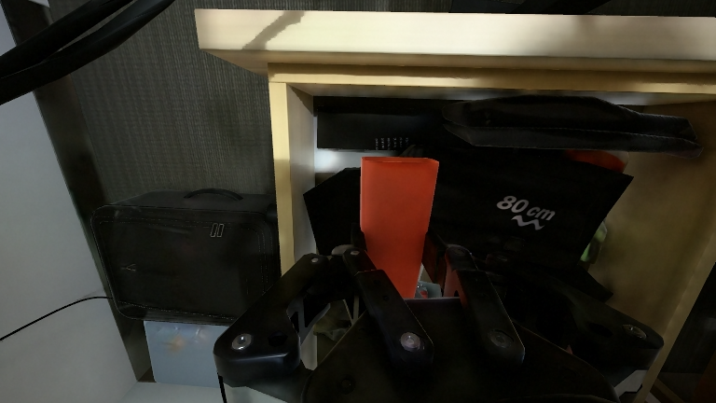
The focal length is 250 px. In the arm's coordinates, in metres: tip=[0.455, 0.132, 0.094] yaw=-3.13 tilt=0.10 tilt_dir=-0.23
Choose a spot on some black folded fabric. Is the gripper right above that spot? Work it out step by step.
Black folded fabric: pixel (594, 131)
Going straight down, the gripper lands at: (384, 207)
Error right in the picture ~ 0.138 m
Error up in the picture ~ 0.070 m
Picture right, in the arm's axes = (cos(yaw), sin(yaw)) = (cos(-3.13), sin(-3.13)) = (-1.000, -0.012)
Picture up, in the arm's axes = (-sin(yaw), cos(yaw)) = (0.012, -1.000)
Move = error right * picture right + error up * picture up = 0.138 * (-1.000, -0.012) + 0.070 * (0.012, -1.000) = (-0.137, -0.072) m
Target = tip + move = (0.455, 0.132) + (-0.137, -0.072) = (0.318, 0.060) m
Length of the move = sqrt((-0.137)**2 + (-0.072)**2) = 0.155 m
Lined up (within 0.02 m)? 0.155 >= 0.02, so no
